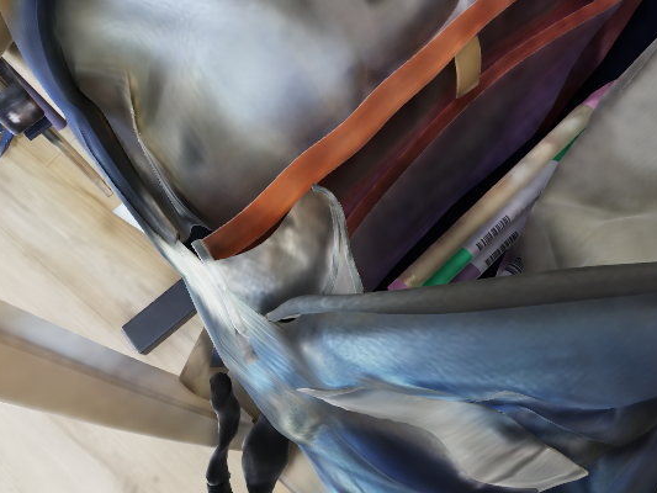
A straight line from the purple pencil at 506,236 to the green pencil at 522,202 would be 1.8 cm long.
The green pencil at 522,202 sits 24.4 cm from the camera.
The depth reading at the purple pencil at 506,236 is 23.9 cm.
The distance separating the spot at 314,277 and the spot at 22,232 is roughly 107.7 cm.
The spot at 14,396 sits 21.5 cm from the camera.
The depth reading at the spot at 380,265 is 33.9 cm.
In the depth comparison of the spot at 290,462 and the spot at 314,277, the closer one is the spot at 314,277.
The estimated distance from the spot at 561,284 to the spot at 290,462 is 40.3 cm.
